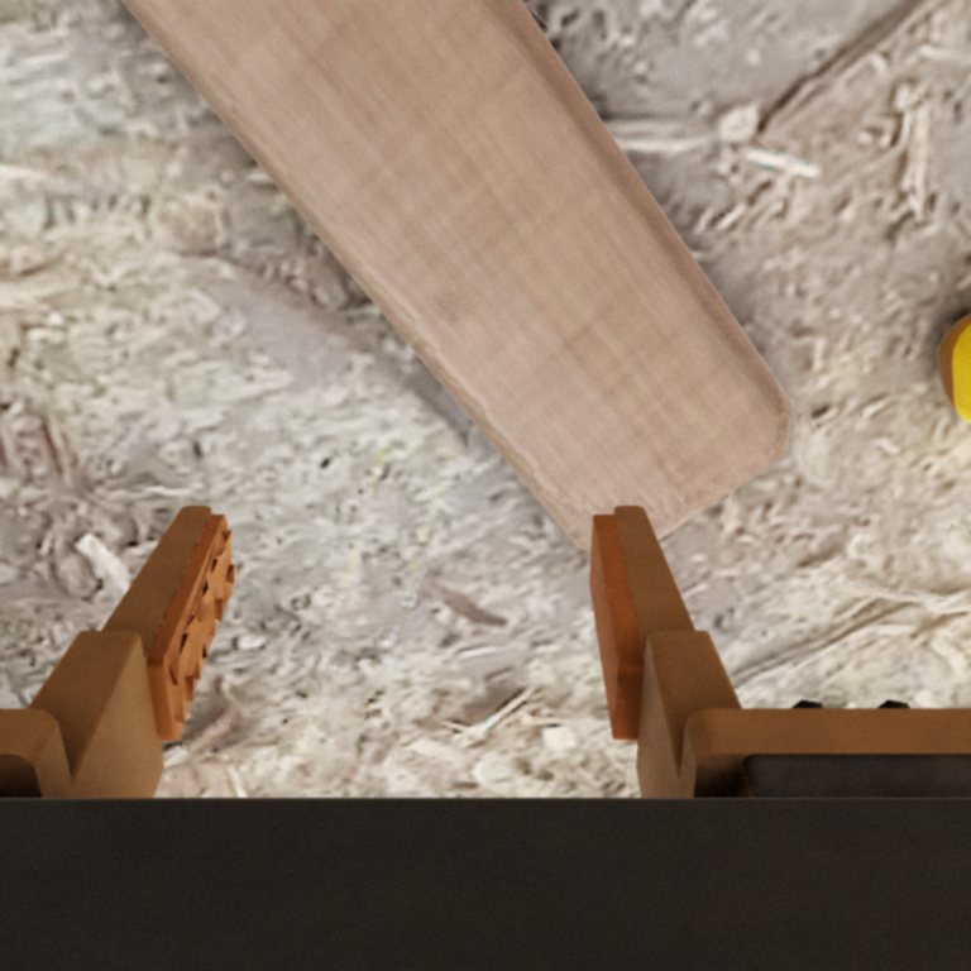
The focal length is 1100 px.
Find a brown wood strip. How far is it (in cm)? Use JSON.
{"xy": [397, 113], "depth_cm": 16.9}
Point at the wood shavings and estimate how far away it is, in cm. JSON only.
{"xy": [445, 754], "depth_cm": 24.6}
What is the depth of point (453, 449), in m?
0.21
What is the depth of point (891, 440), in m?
0.22
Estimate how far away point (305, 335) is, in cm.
20.2
